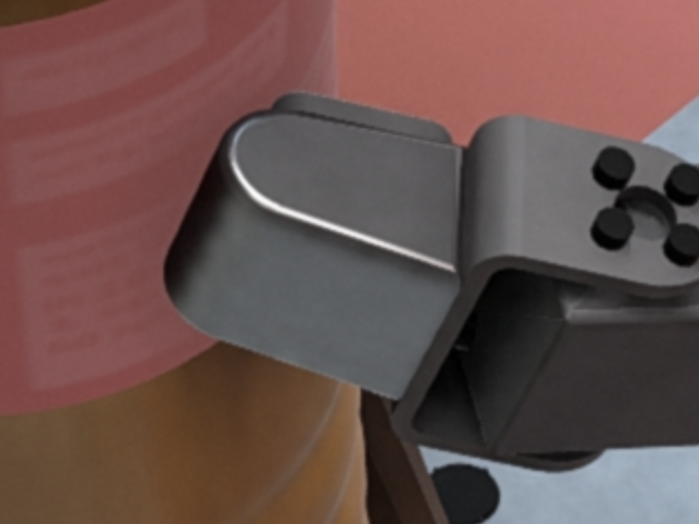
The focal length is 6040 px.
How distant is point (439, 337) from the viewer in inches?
22.60

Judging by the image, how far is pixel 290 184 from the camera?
1.861 feet

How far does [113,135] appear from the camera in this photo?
1.854 ft

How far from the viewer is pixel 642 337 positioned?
22.52 inches

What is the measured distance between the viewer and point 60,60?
1.816 feet

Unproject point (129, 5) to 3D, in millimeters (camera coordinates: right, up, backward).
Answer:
(-20, 23, -552)

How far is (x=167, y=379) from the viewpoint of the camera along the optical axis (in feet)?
1.967

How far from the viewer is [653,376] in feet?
1.899

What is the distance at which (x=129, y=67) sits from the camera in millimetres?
558

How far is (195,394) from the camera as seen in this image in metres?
0.604

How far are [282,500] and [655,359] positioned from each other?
0.224ft

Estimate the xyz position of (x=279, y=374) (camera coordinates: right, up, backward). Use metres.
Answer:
(-0.007, -0.011, -0.615)

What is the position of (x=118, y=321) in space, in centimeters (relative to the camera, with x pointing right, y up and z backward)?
(-2.2, -0.6, -58.9)
